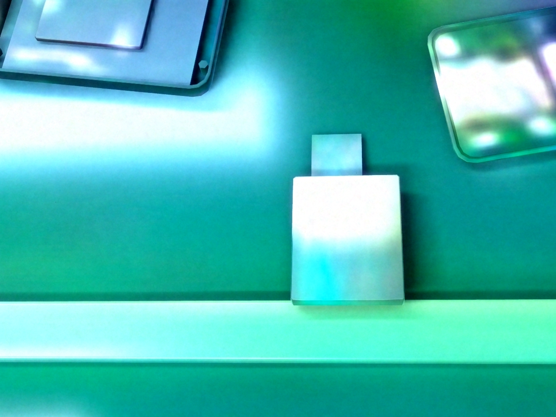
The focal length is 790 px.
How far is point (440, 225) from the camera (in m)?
0.518
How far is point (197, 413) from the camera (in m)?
0.485
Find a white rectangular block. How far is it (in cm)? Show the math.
Position in the image: (345, 217)
Opposite edges: (292, 219), (401, 219)
Apparent size = 401 - 292 = 109 px
True size ≈ 6.9 cm
Distance = focal length * true size / apparent size = 790 * 6.9 / 109 = 50.0 cm
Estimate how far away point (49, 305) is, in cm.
51.1
